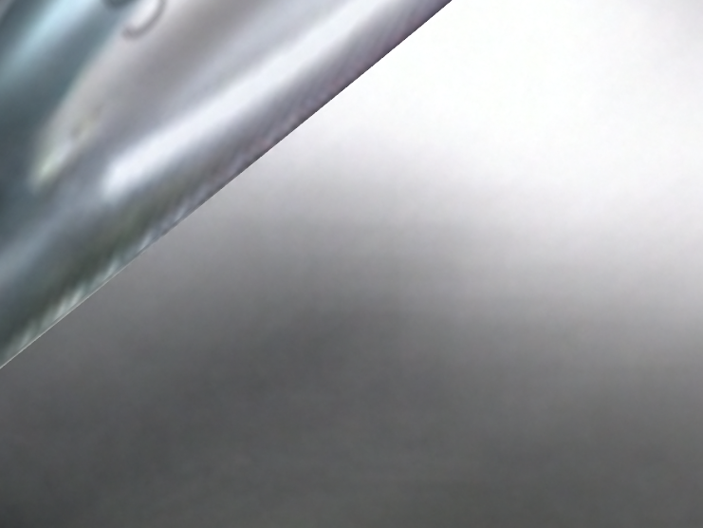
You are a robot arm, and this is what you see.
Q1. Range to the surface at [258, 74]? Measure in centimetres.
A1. 10.4 cm

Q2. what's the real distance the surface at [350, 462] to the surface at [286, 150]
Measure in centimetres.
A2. 4.7 cm

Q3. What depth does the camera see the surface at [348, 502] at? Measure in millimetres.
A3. 204 mm

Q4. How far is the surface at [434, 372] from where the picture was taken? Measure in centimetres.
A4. 20.2 cm

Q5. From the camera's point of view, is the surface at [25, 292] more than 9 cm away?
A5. yes

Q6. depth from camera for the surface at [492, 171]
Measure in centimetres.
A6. 20.0 cm

